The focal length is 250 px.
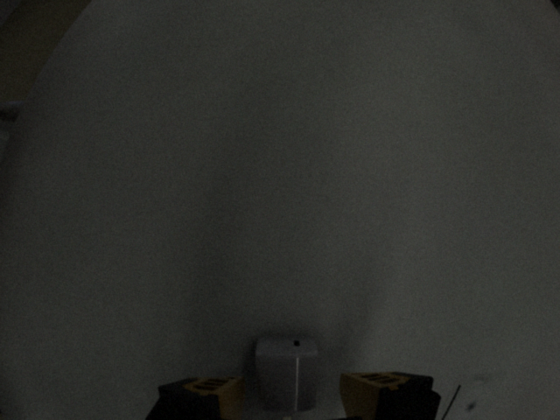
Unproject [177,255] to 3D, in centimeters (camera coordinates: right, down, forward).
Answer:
(-7.0, 3.1, 16.1)

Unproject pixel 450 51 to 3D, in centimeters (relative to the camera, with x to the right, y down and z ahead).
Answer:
(18.4, -17.1, 19.0)

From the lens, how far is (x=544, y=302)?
15.3 cm

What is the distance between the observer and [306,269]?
160mm

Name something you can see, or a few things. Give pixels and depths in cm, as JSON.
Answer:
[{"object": "white charger adapter", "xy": [280, 371], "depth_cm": 12.0}]

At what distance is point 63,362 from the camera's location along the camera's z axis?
14.4 centimetres

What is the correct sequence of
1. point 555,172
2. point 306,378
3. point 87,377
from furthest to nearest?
point 555,172, point 87,377, point 306,378

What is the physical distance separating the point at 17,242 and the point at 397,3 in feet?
1.619

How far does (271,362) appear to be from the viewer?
0.121 metres

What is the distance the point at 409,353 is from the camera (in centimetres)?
15.1

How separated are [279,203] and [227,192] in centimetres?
3.6

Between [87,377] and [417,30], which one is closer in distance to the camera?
[87,377]

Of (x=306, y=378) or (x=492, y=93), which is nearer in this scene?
(x=306, y=378)

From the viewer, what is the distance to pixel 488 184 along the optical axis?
170 mm

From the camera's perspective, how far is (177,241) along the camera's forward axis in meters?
0.162

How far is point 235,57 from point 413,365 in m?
0.286

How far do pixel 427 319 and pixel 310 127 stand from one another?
6.64 inches

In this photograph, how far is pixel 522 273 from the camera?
15.8cm
